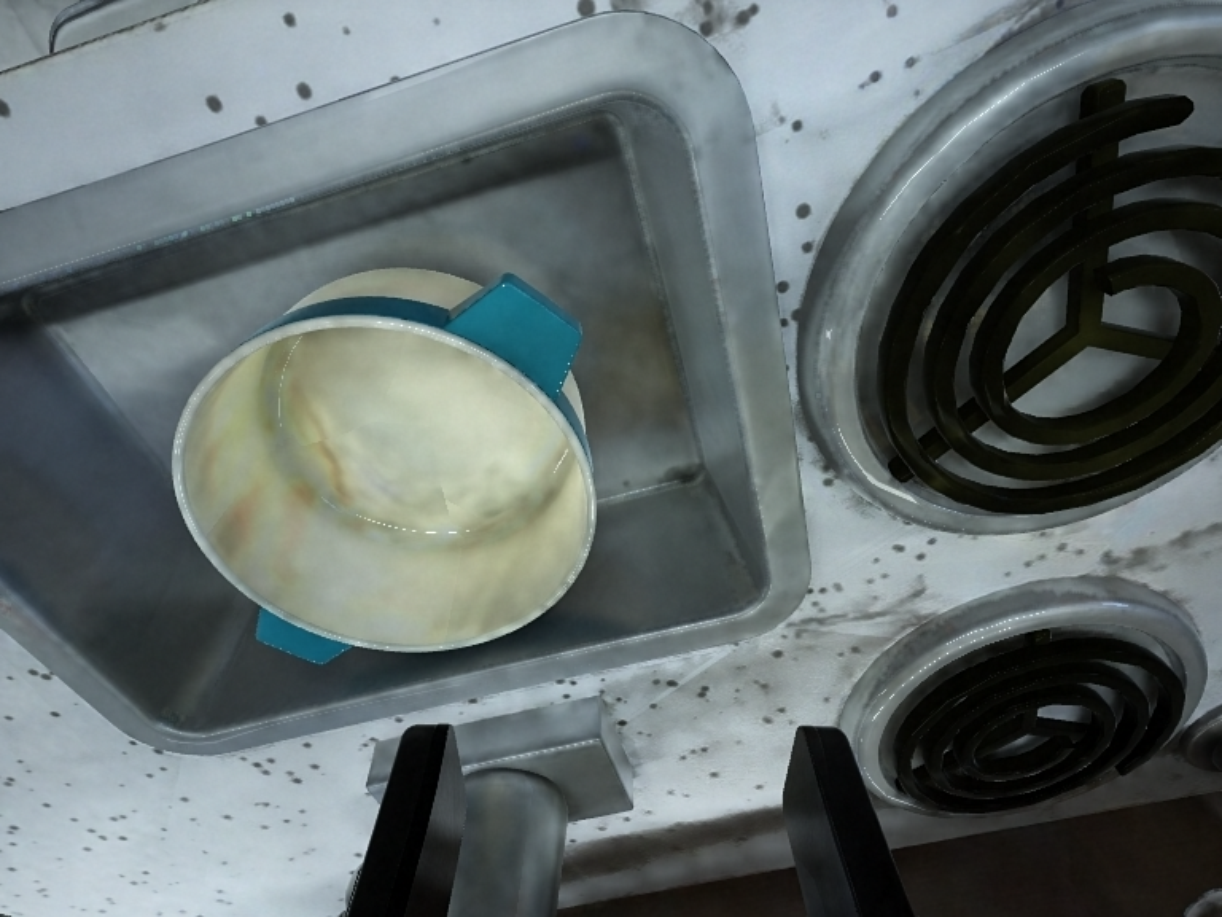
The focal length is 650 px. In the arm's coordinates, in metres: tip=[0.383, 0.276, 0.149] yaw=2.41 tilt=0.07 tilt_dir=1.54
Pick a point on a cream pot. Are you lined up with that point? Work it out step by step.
Cream pot: pixel (400, 473)
Where the gripper would land: (596, 345)
Error right in the picture ≈ -0.078 m
Error up in the picture ≈ -0.050 m
Picture right, in the arm's axes = (cos(yaw), sin(yaw)) = (cos(2.41), sin(2.41)) = (-0.744, 0.668)
Picture up, in the arm's axes = (-sin(yaw), cos(yaw)) = (-0.668, -0.744)
Move = error right × picture right + error up × picture up = -0.078 × (-0.744, 0.668) + (-0.050) × (-0.668, -0.744) = (0.091, -0.015) m
Target = tip + move = (0.383, 0.276) + (0.091, -0.015) = (0.474, 0.261) m
Distance to move = √(0.091² + (-0.015)²) = 0.092 m
Lined up (within 0.02 m)? 0.092 ≥ 0.02, so no
